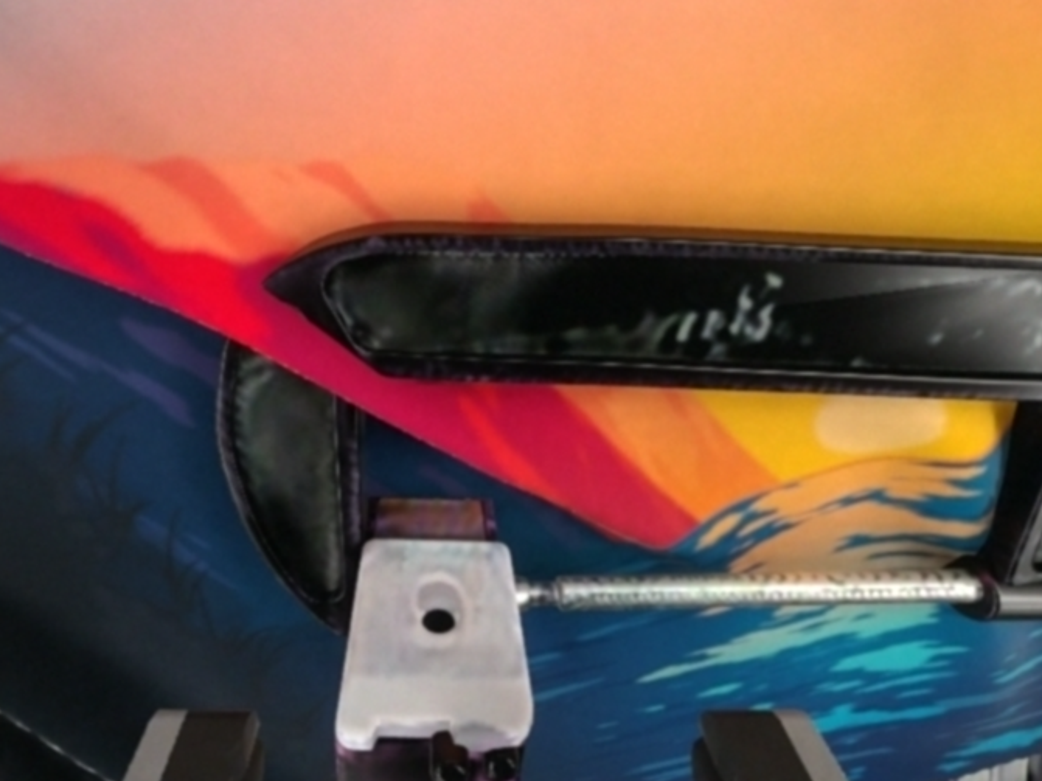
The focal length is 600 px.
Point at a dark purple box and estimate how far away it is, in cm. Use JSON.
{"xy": [455, 725], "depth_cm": 13.3}
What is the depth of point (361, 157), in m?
0.166
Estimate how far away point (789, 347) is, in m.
0.177
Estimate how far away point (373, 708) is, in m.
0.136
